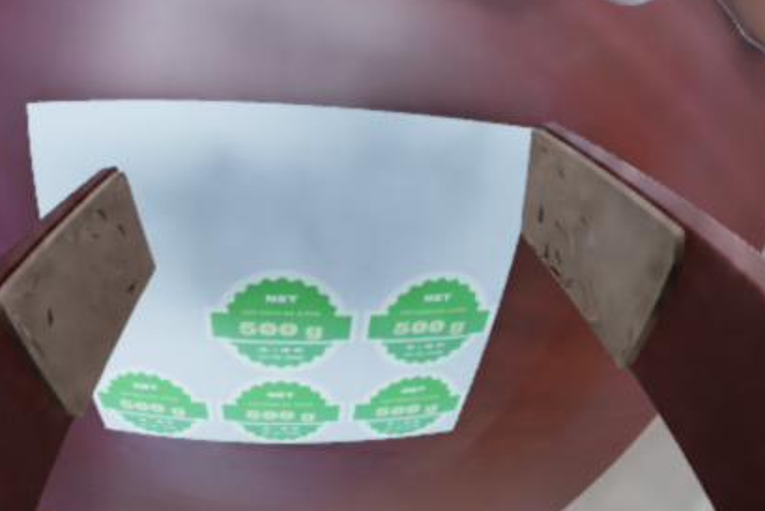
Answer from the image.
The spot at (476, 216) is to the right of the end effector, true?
Yes

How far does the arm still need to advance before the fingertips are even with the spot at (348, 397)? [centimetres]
4.5 cm

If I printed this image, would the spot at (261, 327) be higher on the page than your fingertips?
No

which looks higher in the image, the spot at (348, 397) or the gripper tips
The gripper tips

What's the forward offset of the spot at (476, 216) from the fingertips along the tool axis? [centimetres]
5.7 cm

